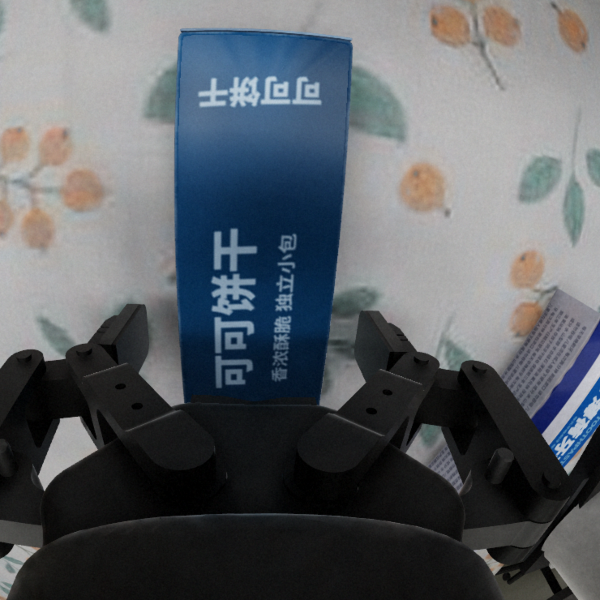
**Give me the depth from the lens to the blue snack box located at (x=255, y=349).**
Approximately 0.127 m.

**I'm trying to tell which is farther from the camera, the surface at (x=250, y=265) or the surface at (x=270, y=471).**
The surface at (x=250, y=265).

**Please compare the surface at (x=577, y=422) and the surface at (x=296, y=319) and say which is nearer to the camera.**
The surface at (x=296, y=319).

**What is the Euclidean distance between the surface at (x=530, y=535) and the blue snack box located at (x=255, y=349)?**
Approximately 0.098 m.

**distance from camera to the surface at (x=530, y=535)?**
Approximately 0.064 m.

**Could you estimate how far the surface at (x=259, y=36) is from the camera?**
Approximately 0.091 m.

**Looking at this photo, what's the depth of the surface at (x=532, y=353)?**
Approximately 0.187 m.

